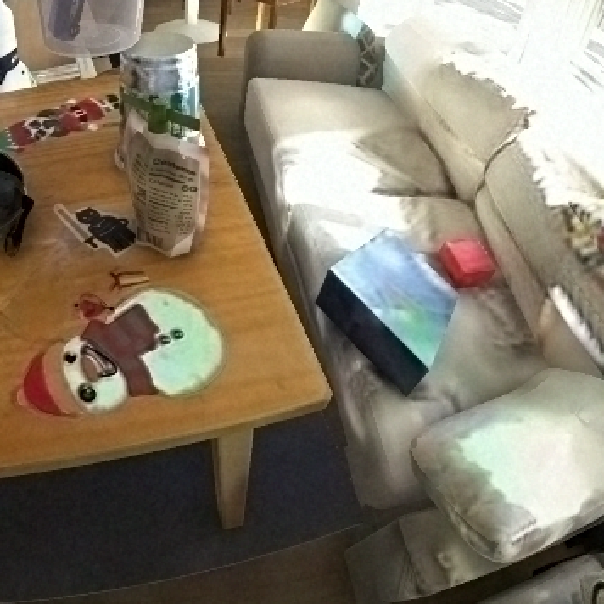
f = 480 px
What is the distance between the camera and the blue box at column 401, row 309? (in mm) Tell me briefly.
Answer:
Estimated at 1007mm.
Which is closer to the camera if you compare the spot at column 340, row 540 and the spot at column 301, row 450? Answer in a sentence.
Answer:
Pretty sure it's the spot at column 301, row 450.
Of the two, the spot at column 372, row 285 and the spot at column 333, row 504, which is closest to the camera? Answer in a sentence.
Answer:
That would be the spot at column 333, row 504.
Please compute the straight-line distance between the spot at column 301, row 450 and the blue box at column 401, row 309. (in mm) Tell me briefly.
Answer:
Straight line: 361mm.
Compute the depth difference, the spot at column 326, row 591 minus the spot at column 51, row 255. (in mm) Answer in a sentence.
Answer:
It's 681mm farther away.
What is the depth value of the spot at column 229, row 185? (in mm) Answer in a sentence.
Answer:
The camera is 449mm from the spot at column 229, row 185.
Estimate how far the spot at column 340, row 540 lies from the spot at column 372, row 285 in the physical scene. (in mm) Answer in a sentence.
Answer:
That's roughly 648mm.
